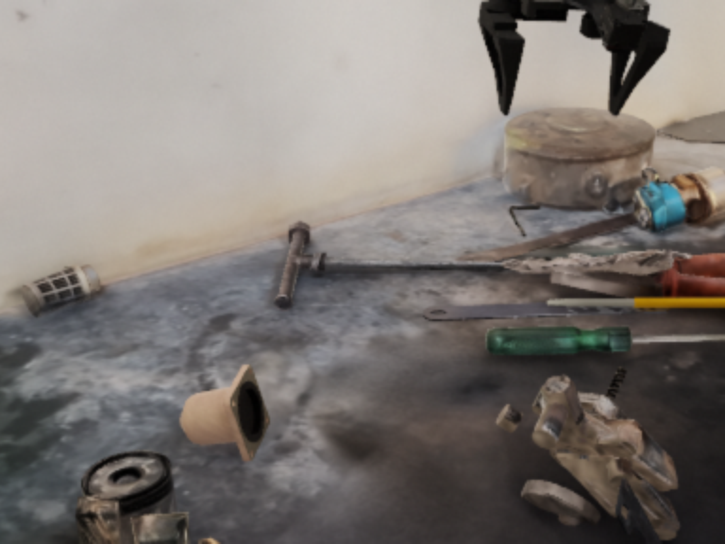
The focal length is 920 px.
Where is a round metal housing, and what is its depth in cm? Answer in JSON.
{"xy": [554, 144], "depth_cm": 87.7}
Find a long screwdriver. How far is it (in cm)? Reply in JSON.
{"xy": [603, 337], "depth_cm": 63.4}
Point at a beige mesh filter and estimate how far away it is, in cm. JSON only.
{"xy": [48, 289], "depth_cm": 67.3}
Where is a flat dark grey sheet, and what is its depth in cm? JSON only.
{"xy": [716, 125], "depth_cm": 116.6}
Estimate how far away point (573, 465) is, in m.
0.472
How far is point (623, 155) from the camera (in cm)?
88.0
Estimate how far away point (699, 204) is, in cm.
83.9
